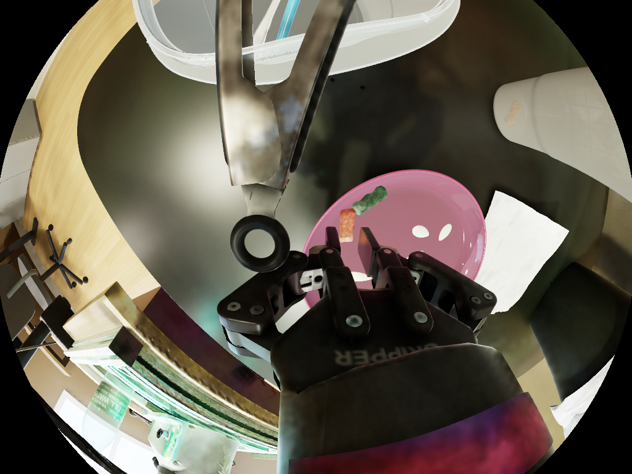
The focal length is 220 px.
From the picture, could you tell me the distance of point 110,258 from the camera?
1035 mm

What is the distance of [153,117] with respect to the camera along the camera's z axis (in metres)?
0.14

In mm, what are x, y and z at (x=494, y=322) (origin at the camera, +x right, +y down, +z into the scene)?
(300, 143, 267)

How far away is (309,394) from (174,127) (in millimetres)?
203

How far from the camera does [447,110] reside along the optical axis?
0.14 m

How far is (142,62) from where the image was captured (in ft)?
0.36

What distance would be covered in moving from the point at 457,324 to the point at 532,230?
0.25m

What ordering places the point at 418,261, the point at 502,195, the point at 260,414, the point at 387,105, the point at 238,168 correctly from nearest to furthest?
the point at 238,168 < the point at 418,261 < the point at 387,105 < the point at 502,195 < the point at 260,414

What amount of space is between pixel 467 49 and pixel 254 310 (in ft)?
0.82

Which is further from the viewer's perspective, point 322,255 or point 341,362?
point 322,255

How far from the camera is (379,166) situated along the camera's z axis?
165 millimetres

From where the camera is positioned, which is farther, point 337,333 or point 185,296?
point 185,296

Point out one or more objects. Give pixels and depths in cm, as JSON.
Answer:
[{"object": "orange sweet", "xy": [345, 233], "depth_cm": 17.8}, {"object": "green sweet", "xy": [376, 198], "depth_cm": 16.5}]

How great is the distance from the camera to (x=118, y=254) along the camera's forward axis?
101.8cm

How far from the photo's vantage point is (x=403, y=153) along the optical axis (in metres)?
0.16

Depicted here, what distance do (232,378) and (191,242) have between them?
0.27 m

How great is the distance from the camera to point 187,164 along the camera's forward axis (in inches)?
6.33

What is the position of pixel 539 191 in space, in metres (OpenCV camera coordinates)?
(0.274, -0.056, 0.167)
